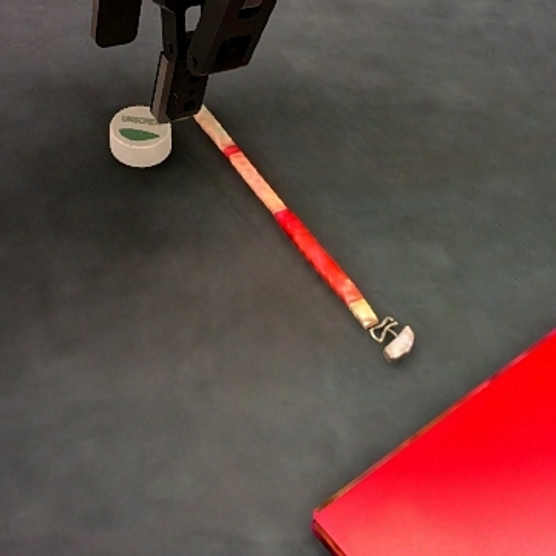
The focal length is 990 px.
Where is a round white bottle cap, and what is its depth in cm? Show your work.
Pixel: (139, 133)
Edge pixels: (110, 136), (171, 136)
Size in the image = 171 − 110 = 61 px
True size ≈ 3.0 cm
Depth = focal length × true size ÷ size in the image = 990 × 3.0 ÷ 61 = 48.7 cm
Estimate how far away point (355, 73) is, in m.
0.57
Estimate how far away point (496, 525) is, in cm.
39.7
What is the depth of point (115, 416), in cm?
41.7
